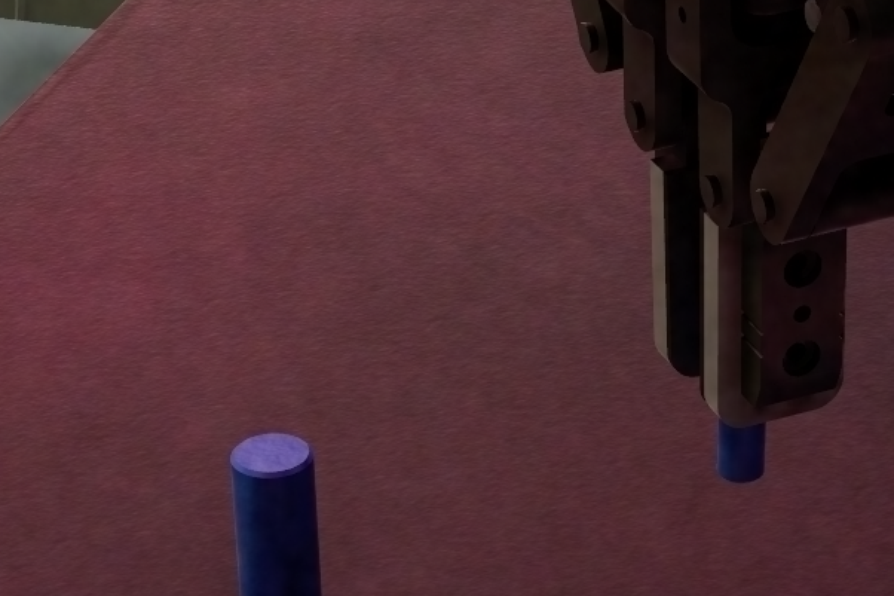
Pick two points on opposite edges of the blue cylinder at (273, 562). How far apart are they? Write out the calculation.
Physical span ~ 1.5 cm
Edges: (237, 565), (319, 560)
Span in pixels = sqrt((319 - 237)**2 + (565 - 560)**2) = 82 px
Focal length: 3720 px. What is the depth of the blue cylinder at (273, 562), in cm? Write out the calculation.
Depth = focal length * physical span / span in pixels = 3720 * 1.5 / 82 = 68.0 cm
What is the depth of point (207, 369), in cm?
81.2
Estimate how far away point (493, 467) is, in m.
0.77
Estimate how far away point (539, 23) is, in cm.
95.7
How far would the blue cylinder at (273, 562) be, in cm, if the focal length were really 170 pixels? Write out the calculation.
Depth = focal length * physical span / span in pixels = 170 * 1.5 / 82 = 3.1 cm
